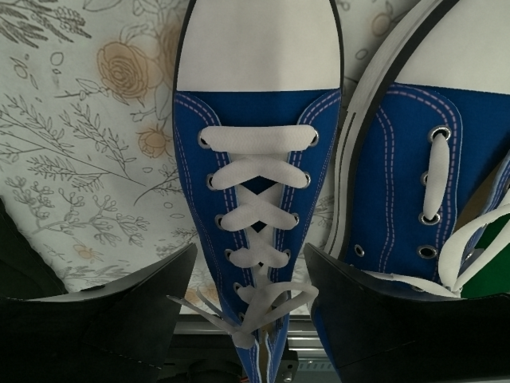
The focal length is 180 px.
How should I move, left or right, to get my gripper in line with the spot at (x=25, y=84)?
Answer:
left
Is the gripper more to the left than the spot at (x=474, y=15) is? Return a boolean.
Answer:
true
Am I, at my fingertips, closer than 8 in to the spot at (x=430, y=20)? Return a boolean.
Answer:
true
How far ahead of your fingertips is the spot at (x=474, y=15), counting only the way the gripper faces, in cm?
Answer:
0.8 cm
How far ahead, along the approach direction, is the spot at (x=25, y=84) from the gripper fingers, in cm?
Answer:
3.9 cm
